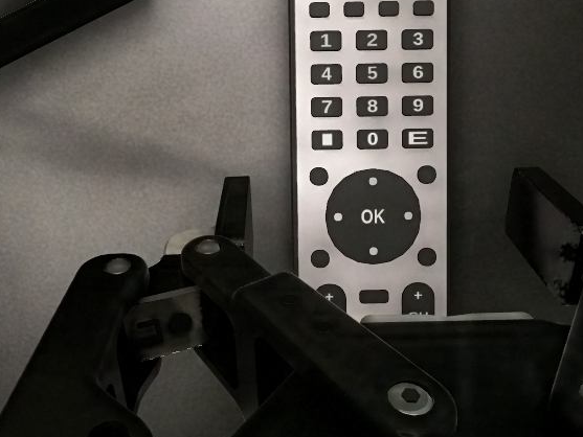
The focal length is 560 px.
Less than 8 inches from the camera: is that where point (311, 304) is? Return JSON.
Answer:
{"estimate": true}
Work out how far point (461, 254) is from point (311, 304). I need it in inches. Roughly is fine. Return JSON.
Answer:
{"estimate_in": 5}
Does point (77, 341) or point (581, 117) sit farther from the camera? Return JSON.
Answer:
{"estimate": "point (581, 117)"}
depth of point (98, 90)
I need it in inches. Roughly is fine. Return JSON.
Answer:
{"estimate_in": 7}
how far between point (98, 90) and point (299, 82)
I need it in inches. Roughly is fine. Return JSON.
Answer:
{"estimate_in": 3}
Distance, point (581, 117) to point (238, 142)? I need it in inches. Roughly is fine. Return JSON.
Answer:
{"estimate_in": 5}
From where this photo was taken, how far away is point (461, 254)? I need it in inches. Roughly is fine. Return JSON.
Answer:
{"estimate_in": 8}
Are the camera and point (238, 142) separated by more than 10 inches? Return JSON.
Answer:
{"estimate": false}
